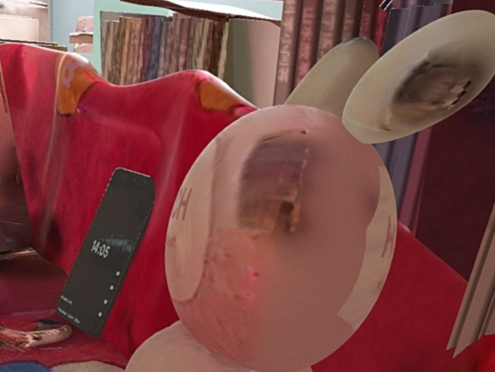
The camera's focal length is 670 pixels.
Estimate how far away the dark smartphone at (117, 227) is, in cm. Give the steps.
Actual size ≈ 14.6 cm
Endpoints: (75, 326), (141, 174)
Size in the image = √((141 − 75)² + (326 − 174)²) = 166 px
Depth = focal length × actual size ÷ size in the image = 670 × 14.6 ÷ 166 = 58.9 cm
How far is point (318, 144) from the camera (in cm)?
32.0
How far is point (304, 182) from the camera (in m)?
0.309
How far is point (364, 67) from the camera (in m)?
0.426
